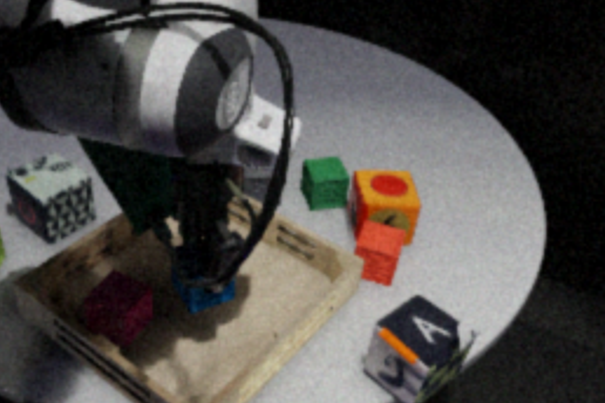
Input: Given the patterned block seen at (376, 195) and the pink block seen at (116, 322), return the one farther from the camera.
Output: The patterned block
Input: Can the hand, opened 18 cm, get around the green block seen at (322, 186)? True or false?
Output: True
Input: In this picture, how far from the camera is the patterned cube seen at (50, 181)?
Output: 86.9 cm
